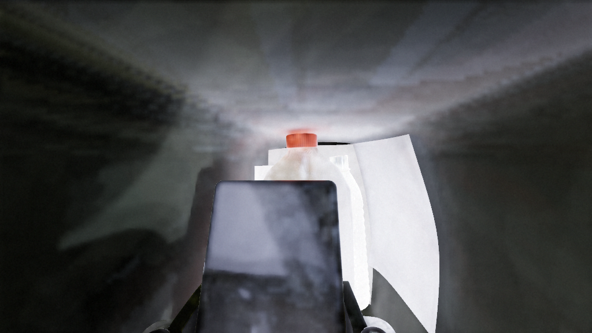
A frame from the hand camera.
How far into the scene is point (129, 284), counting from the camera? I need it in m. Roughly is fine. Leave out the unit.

0.10

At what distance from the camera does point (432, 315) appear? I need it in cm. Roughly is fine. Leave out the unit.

21

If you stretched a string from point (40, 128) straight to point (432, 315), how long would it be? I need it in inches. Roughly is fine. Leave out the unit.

12

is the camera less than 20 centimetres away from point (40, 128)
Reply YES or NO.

YES

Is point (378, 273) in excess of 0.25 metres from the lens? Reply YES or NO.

YES

